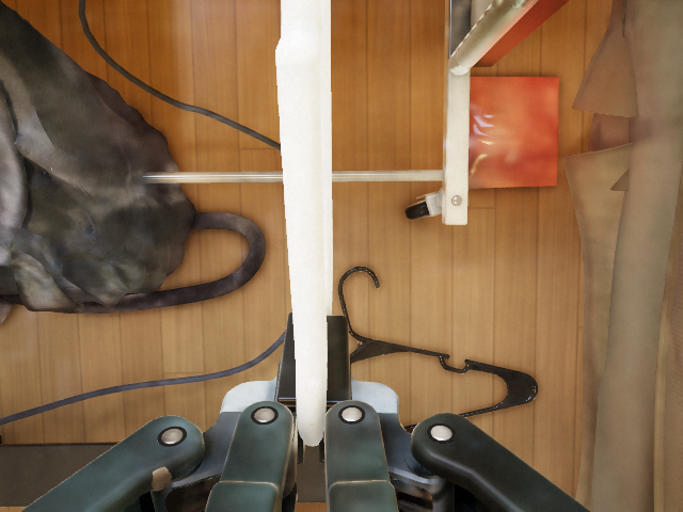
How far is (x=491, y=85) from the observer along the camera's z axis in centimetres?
81.5

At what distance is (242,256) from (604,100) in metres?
0.495

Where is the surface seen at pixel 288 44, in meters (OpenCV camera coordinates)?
(-0.008, -0.031, 0.094)

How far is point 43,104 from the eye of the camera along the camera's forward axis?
51.2cm

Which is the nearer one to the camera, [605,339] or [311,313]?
[311,313]

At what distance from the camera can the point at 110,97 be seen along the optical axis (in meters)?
0.729

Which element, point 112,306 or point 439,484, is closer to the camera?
point 439,484

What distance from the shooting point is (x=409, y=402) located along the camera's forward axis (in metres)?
0.878

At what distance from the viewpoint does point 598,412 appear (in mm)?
803

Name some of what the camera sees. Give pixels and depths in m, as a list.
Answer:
- white plastic hanger (312, 48): 0.095 m
- clothes rack (456, 155): 0.720 m

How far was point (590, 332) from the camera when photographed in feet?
2.698

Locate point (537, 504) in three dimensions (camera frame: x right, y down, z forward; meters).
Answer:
(0.035, 0.044, 0.113)

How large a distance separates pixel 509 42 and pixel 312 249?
648mm

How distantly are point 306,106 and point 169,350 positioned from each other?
2.696ft

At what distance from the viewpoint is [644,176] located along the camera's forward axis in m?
0.648

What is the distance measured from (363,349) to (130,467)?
0.751 metres

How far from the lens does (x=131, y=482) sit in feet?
0.392
